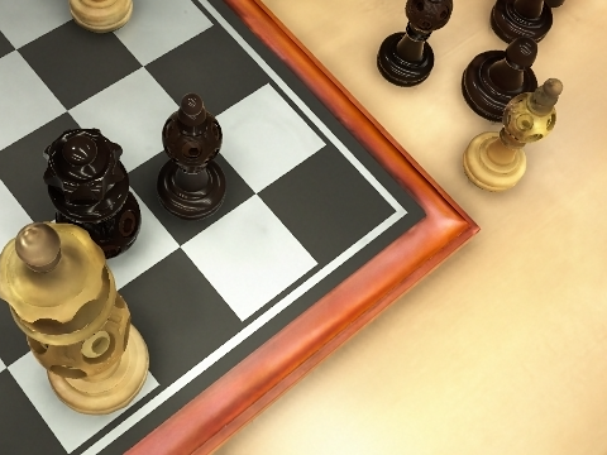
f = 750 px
Query: Work out how far the dark chess pawn at (x=492, y=70) is from the camera's viewpoint.
(1) 362 mm (2) 208 mm
Result: 1
Query: Camera-to-pixel (x=302, y=80) range?
(1) 105 mm (2) 610 mm (3) 189 mm (4) 340 mm
Result: 4
Query: Measure how far the dark chess pawn at (x=492, y=70) and pixel (x=539, y=408) are from each other.
(1) 158 mm (2) 308 mm (3) 601 mm (4) 1175 mm
Result: 1
Query: Distance from pixel (x=302, y=80) to pixel (x=325, y=138)?
(1) 60 mm (2) 32 mm
Result: 2
Query: Guess how far pixel (x=539, y=408) is from the lens.
(1) 548 mm (2) 314 mm
Result: 2
Query: What's the z-distance of pixel (x=344, y=378) from the camera?
(1) 153 mm (2) 307 mm
Result: 2
